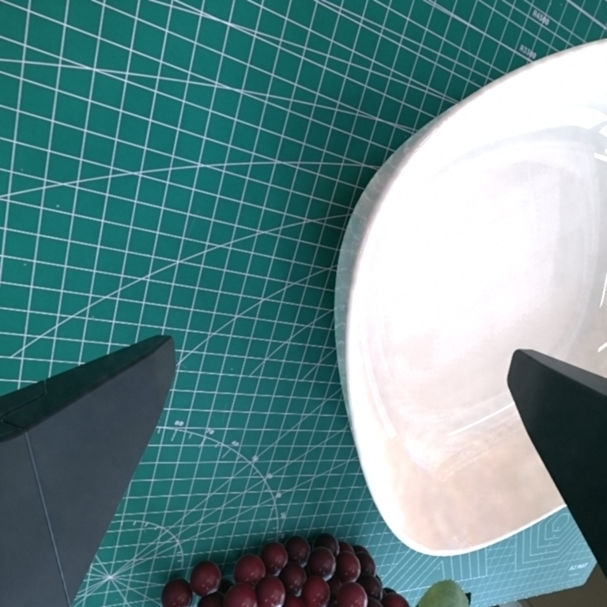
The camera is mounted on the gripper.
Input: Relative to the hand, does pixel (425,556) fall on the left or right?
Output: Right.
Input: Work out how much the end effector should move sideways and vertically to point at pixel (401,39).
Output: Right: 2.9 centimetres, up: 9.2 centimetres.
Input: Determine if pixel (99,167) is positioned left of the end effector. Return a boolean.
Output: True
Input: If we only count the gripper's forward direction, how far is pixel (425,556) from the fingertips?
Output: Approximately 13.0 centimetres.
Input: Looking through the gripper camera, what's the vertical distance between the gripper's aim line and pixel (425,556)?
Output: Down: 23.8 centimetres.
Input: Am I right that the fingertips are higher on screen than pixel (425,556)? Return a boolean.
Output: True.
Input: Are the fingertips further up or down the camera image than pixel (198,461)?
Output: Up.
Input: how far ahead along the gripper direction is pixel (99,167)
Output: Approximately 6.3 centimetres.
